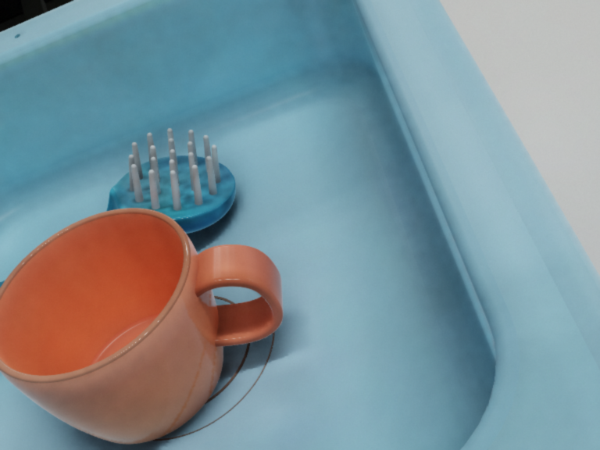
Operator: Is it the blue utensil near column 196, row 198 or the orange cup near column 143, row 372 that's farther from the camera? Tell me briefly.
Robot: The blue utensil is further.
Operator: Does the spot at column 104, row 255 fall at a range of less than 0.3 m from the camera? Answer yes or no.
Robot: yes
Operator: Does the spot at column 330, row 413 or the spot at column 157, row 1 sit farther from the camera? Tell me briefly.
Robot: Looks like the spot at column 157, row 1.
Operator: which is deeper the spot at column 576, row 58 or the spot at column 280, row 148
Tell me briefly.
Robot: The spot at column 576, row 58 sits farther back.
